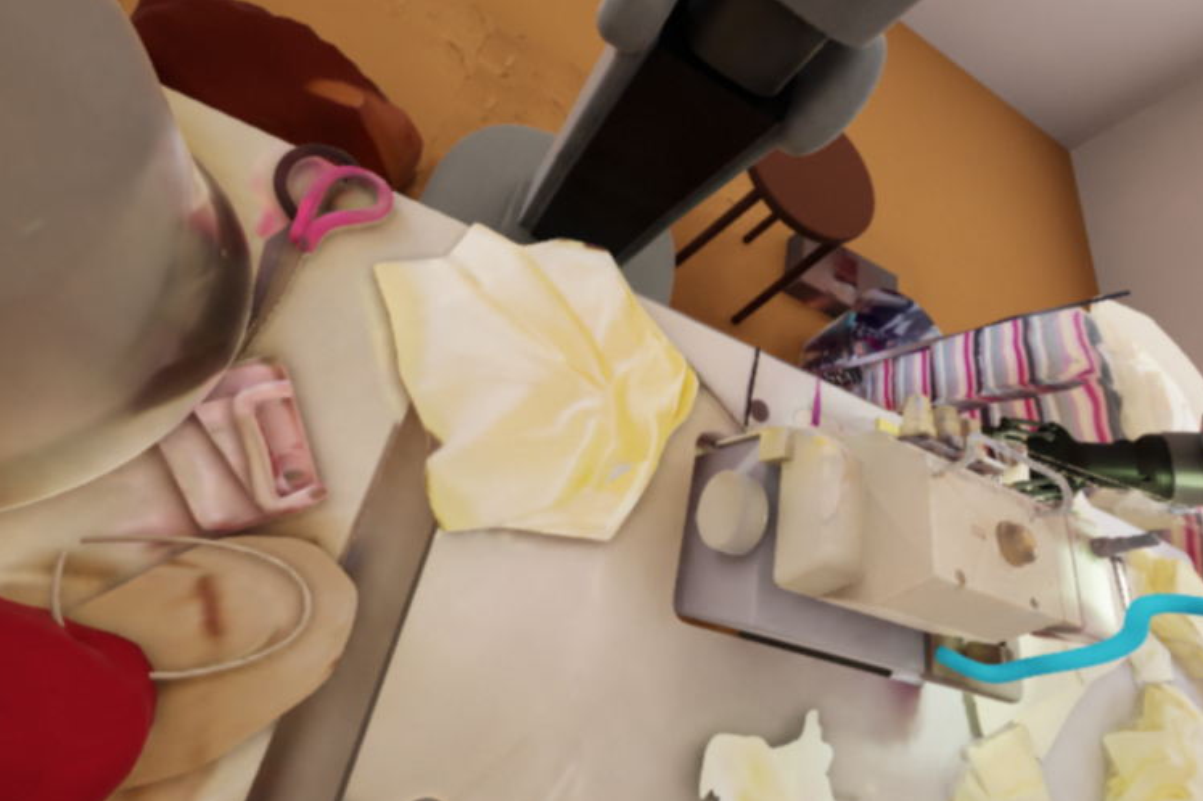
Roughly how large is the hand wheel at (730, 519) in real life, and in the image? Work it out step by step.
True size ~ 6.2 cm
Edge pixels: (720, 549), (745, 476)
Size in the image = sqrt((745 - 720)**2 + (549 - 476)**2) = 77 px
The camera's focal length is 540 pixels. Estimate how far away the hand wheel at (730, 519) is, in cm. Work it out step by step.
Depth = focal length * true size / size in the image = 540 * 6.2 / 77 = 43.5 cm
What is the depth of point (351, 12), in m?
1.349
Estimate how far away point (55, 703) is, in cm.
25.2
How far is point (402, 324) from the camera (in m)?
0.449
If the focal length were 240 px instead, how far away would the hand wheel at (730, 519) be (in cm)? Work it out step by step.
Depth = focal length * true size / size in the image = 240 * 6.2 / 77 = 19.3 cm
